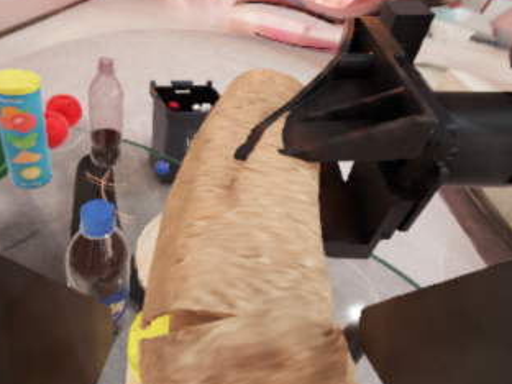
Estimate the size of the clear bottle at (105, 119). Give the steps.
Actual size: about 21.4 cm
Opposite edges: (105, 57), (105, 167)
Size in the image = 167 - 57 = 110 px
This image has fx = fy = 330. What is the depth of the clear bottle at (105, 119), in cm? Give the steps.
Depth = focal length * actual size / size in the image = 330 * 21.4 / 110 = 64.2 cm
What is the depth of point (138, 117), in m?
1.590
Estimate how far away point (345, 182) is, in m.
0.222
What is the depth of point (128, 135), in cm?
145.5
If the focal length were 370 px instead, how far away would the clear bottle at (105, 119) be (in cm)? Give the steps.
Depth = focal length * actual size / size in the image = 370 * 21.4 / 110 = 72.0 cm
